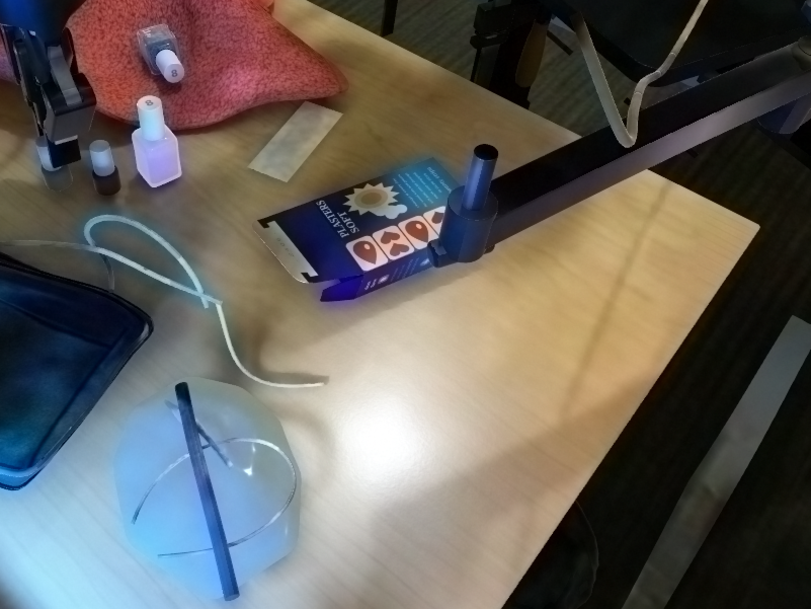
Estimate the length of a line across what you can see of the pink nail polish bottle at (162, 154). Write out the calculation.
Physical size ≈ 3.5 cm
Endpoints: (135, 159), (179, 152)
Size in pixels = √((179 - 135)² + (159 - 152)²) = 45 px
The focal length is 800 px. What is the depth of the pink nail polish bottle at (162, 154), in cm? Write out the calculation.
Distance = focal length · physical size / size in pixels = 800 · 3.5 / 45 = 62.2 cm
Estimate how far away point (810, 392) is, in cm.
137.5
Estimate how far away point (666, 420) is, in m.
1.337
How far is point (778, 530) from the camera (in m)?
1.220
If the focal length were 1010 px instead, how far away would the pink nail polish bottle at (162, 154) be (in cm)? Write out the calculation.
Distance = focal length · physical size / size in pixels = 1010 · 3.5 / 45 = 78.6 cm
